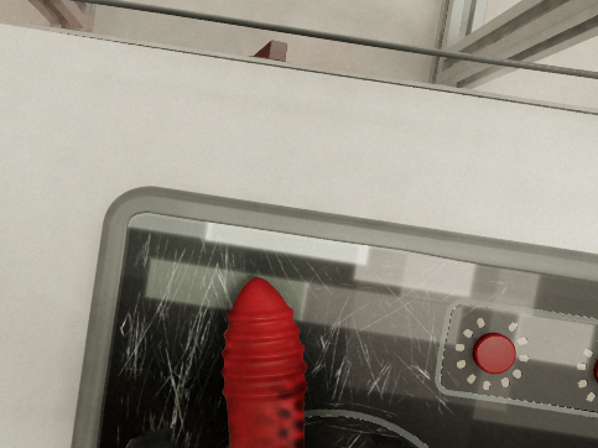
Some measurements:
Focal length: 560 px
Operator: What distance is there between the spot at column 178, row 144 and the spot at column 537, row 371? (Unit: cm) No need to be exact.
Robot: 13 cm
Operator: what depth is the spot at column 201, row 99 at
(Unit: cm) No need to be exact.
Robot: 16 cm
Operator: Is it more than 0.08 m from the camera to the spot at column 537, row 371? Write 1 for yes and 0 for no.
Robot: 1
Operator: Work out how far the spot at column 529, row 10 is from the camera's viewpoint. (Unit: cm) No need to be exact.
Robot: 50 cm
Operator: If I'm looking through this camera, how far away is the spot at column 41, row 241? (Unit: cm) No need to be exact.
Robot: 16 cm
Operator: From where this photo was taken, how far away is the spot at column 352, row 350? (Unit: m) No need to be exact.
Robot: 0.17 m
